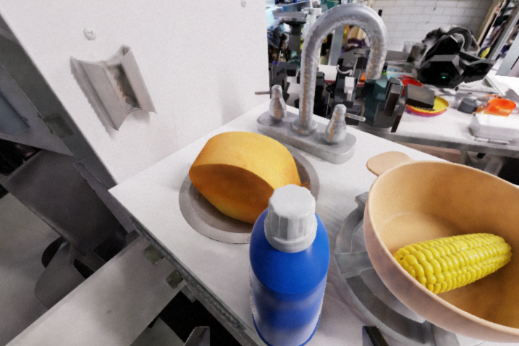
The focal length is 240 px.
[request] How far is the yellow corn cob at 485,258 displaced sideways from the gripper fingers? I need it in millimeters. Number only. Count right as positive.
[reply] 126
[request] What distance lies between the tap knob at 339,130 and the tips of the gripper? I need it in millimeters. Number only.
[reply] 240
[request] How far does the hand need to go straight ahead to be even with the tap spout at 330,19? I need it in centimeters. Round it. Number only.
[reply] 13
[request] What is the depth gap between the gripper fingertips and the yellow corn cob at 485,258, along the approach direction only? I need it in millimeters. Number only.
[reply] 35
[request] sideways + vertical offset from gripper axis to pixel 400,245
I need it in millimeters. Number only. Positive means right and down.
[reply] [90, -26]
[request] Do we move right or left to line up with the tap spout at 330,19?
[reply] right
